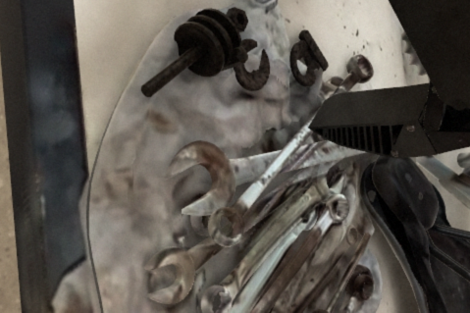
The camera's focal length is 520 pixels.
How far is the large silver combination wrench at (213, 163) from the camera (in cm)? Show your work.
True span ≈ 3.5 cm
Edges: (193, 142), (235, 186)
Span in pixels = √((235 - 193)² + (186 - 142)²) = 61 px
Depth = focal length · true span / span in pixels = 520 · 3.5 / 61 = 29.8 cm
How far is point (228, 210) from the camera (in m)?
0.270
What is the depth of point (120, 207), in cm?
24.9
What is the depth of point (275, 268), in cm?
31.7
